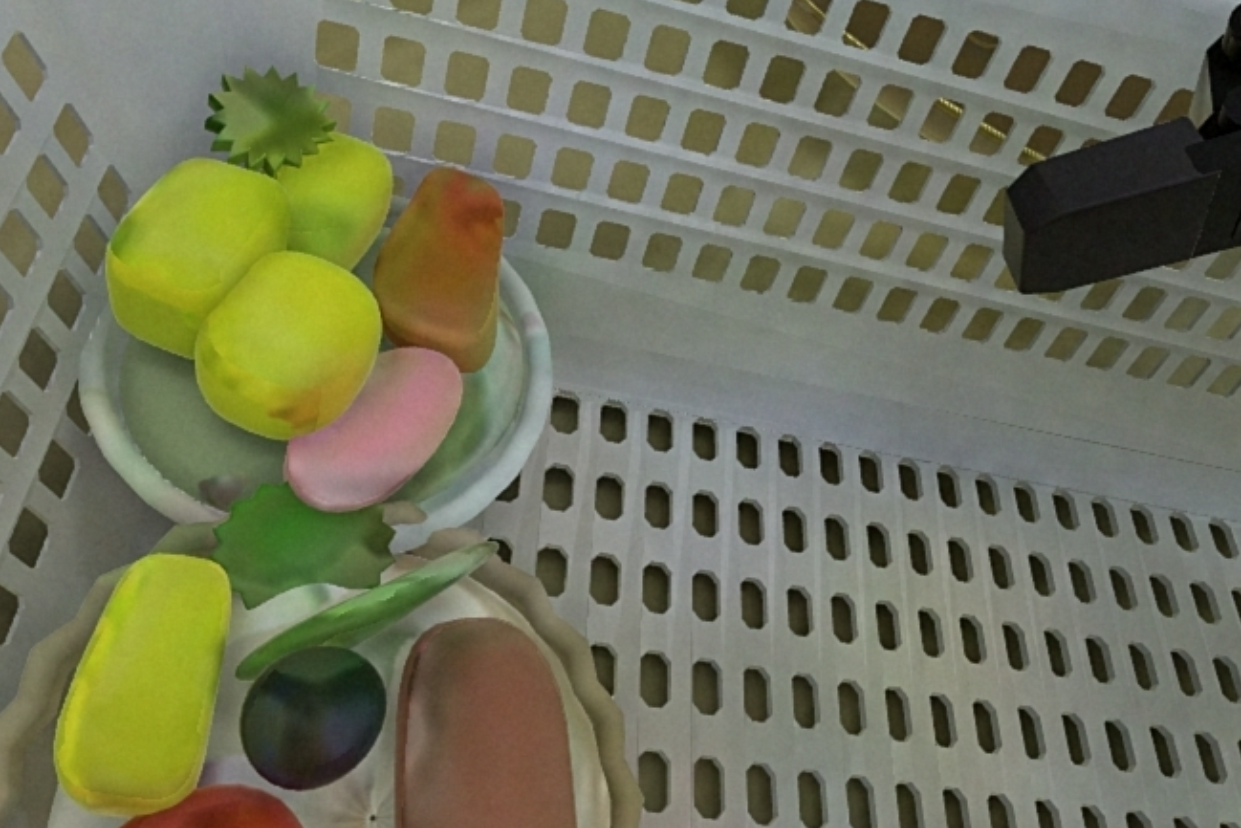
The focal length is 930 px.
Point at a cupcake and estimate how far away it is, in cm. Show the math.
Pixel: (301, 276)
Edge pixels: (115, 229), (525, 461)
Size in the image = √((525 - 115)² + (461 - 229)²) = 471 px
Physical size ≈ 6.1 cm
Distance from the camera = focal length × physical size / size in the image = 930 × 6.1 / 471 = 12.0 cm
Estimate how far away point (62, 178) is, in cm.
12.5
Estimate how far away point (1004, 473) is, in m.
0.204
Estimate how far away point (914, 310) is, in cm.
18.3
